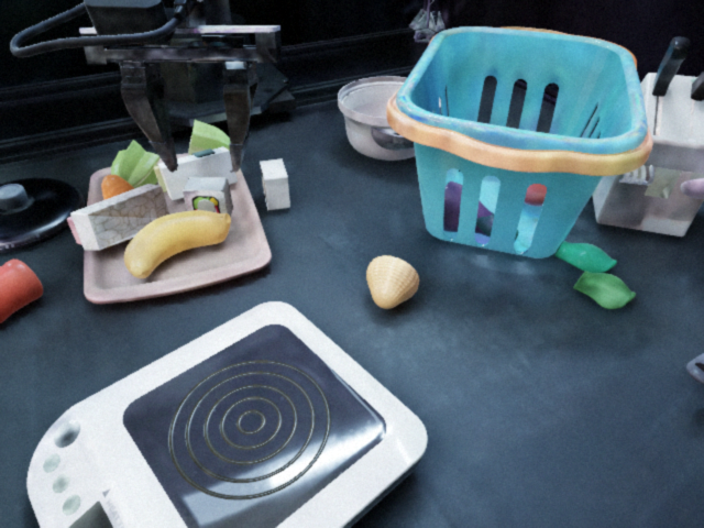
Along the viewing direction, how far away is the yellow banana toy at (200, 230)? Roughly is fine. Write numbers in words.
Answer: forty-four centimetres
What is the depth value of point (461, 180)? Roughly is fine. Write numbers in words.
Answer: fifty-five centimetres
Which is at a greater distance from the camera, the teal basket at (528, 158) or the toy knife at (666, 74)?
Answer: the toy knife
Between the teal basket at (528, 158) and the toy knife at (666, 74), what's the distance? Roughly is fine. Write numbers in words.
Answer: fifteen centimetres
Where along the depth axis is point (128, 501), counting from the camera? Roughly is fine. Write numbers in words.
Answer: twenty-six centimetres
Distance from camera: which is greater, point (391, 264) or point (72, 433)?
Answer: point (391, 264)
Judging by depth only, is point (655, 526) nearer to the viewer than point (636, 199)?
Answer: yes
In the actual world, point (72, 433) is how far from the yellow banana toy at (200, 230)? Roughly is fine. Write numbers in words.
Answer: twenty centimetres
